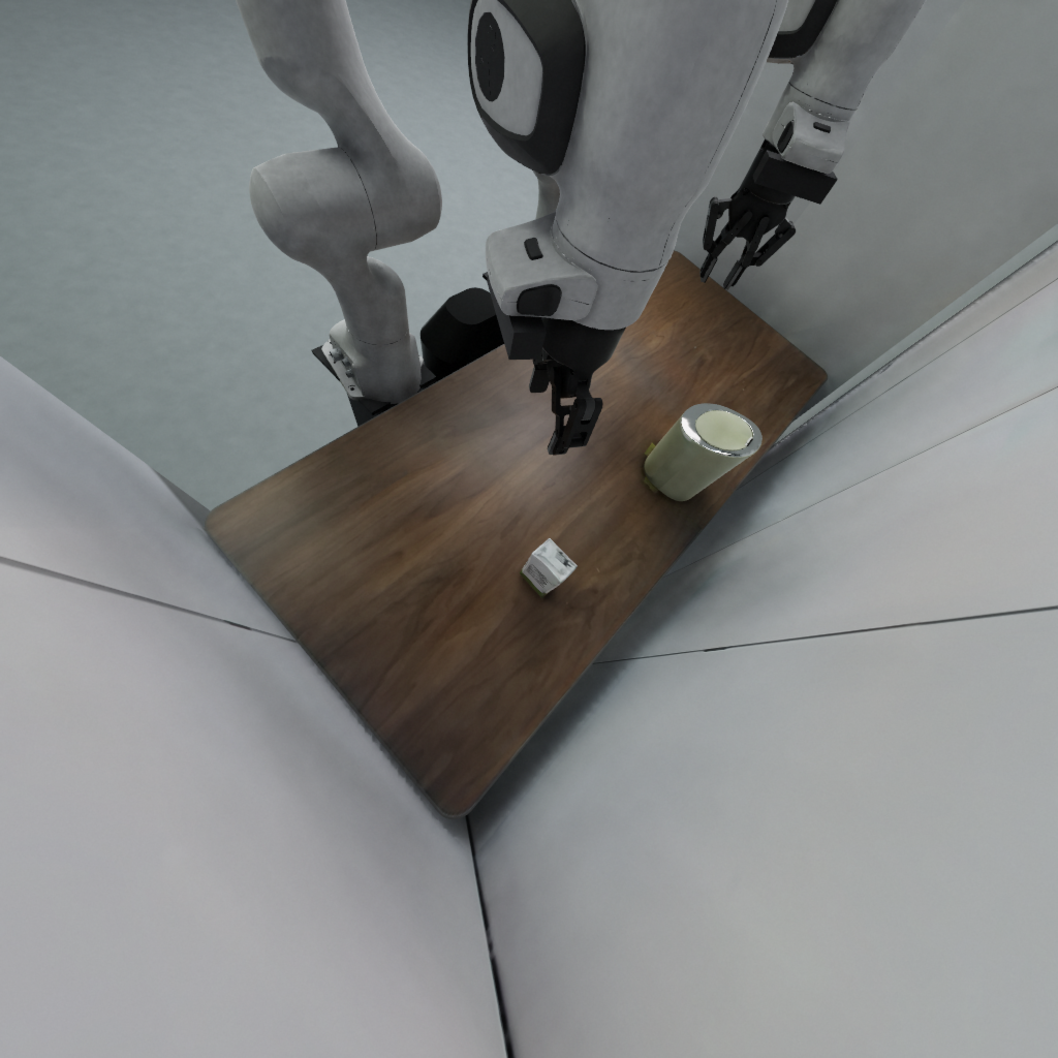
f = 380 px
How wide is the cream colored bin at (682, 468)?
About 13.1 cm

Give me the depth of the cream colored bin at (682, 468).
About 70.2 cm

